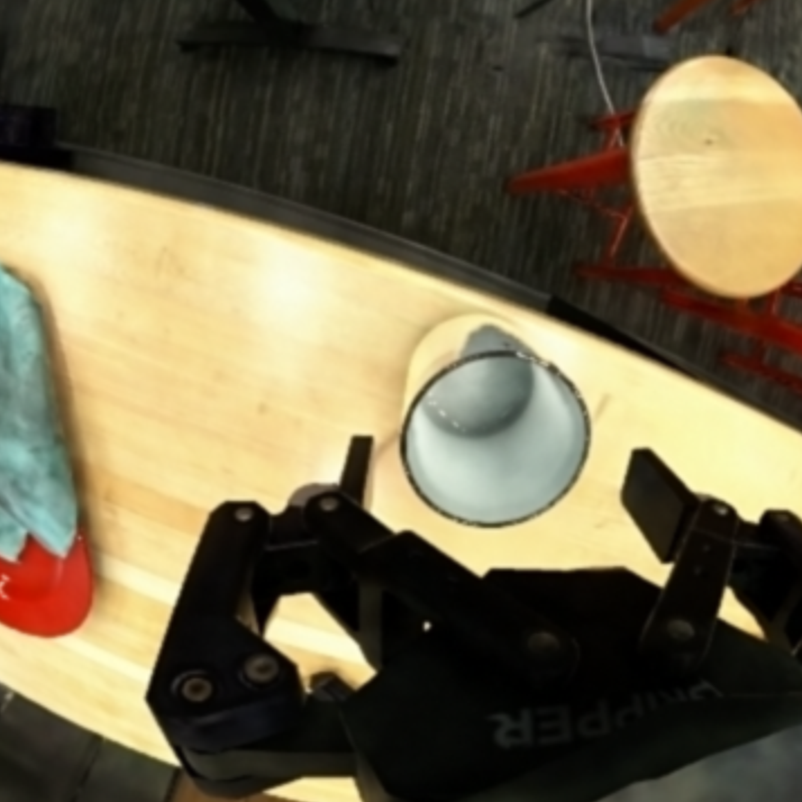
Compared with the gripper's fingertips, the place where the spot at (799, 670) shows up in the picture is lower.
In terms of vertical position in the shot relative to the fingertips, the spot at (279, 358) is further up.
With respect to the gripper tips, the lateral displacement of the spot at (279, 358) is 10.3 cm to the left.
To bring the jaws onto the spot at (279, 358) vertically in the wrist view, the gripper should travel 0.4 cm up.
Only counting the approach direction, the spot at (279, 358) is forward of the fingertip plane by 11.1 cm.
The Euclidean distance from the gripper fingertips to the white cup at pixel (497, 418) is 10.5 cm.
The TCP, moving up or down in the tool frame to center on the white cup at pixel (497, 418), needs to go 2.9 cm down.
